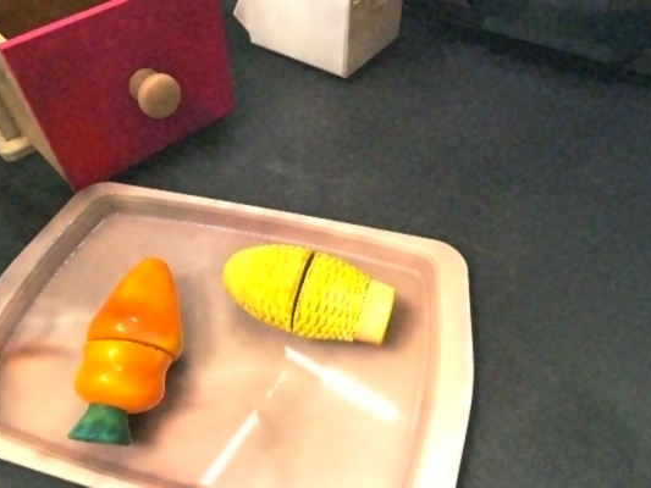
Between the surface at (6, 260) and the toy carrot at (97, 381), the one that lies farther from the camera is the surface at (6, 260).
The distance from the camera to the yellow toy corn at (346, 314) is 21.0 centimeters.
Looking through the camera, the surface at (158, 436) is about 20.5 centimeters away.
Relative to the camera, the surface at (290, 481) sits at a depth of 19.5 centimeters.
